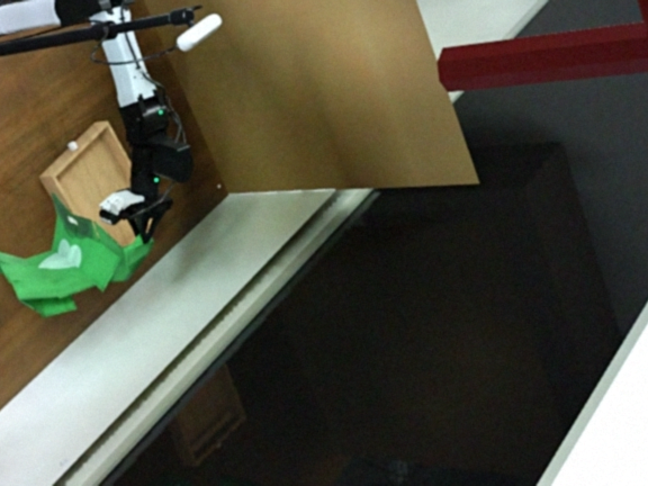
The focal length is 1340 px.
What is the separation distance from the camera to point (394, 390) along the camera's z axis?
2516 millimetres

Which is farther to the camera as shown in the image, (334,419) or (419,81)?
(419,81)

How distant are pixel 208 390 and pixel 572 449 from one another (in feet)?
2.850

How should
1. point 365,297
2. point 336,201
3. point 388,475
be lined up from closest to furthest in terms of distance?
point 388,475, point 365,297, point 336,201

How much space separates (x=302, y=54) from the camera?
3.091 m

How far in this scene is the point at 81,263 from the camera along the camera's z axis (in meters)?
2.747

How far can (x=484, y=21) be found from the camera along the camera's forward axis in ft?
13.448

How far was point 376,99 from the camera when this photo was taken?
10.007ft

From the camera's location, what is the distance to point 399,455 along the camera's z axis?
7.658 feet

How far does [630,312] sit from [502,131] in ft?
3.259

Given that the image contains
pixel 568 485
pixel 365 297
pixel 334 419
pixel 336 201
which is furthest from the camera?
pixel 336 201

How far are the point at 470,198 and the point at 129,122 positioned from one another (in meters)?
0.919

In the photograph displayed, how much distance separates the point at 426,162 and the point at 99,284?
2.736 feet

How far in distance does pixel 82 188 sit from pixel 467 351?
1045 millimetres

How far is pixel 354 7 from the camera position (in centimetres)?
293.4

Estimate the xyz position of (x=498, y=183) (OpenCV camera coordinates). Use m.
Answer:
(0.405, -0.137, 3.116)

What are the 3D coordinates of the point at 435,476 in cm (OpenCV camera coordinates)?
(18.7, 39.1, 224.7)

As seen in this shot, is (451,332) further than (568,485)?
Yes

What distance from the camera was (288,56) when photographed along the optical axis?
10.225 ft

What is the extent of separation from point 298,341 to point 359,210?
55.1cm

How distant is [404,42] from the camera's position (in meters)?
2.917

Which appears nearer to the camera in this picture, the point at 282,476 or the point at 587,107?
the point at 282,476

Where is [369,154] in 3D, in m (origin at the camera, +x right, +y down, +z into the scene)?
(0.107, -0.208, 3.156)
